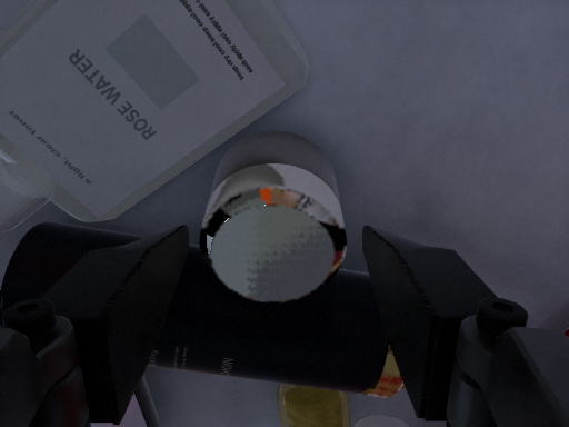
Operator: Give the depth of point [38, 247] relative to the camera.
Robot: 13.2 cm
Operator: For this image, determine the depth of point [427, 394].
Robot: 7.2 cm
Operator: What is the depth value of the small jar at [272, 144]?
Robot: 12.8 cm
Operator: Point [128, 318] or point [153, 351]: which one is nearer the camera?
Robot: point [128, 318]
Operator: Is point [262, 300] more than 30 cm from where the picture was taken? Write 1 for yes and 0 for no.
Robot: 0
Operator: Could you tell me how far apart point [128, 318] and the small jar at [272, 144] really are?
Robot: 6.8 cm
